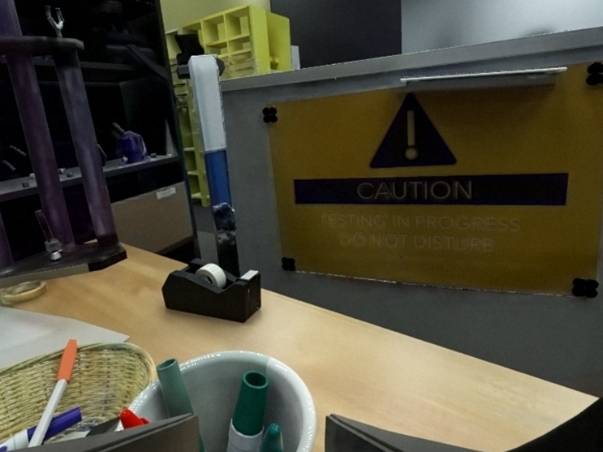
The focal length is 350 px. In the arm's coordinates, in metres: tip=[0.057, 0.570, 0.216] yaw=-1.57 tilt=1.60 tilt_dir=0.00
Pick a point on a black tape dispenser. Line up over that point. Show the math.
Black tape dispenser: pixel (244, 298)
Spot straight below the gripper: below the picture
Error right in the picture ≈ -0.052 m
Error up in the picture ≈ 0.334 m
Picture right, in the arm's axes = (cos(yaw), sin(yaw)) = (cos(-1.57), sin(-1.57)) = (0.001, -1.000)
Picture up, in the arm's axes = (-sin(yaw), cos(yaw)) = (1.000, 0.001)
Move = error right × picture right + error up × picture up = -0.052 × (0.001, -1.000) + 0.334 × (1.000, 0.001) = (0.334, 0.052) m
Goal = tip + move = (0.057, 0.570) + (0.334, 0.052) = (0.391, 0.622) m
Distance to move = √(0.334² + 0.052²) = 0.338 m
Already lined up (within 0.02 m)? 0.338 ≥ 0.02, so no
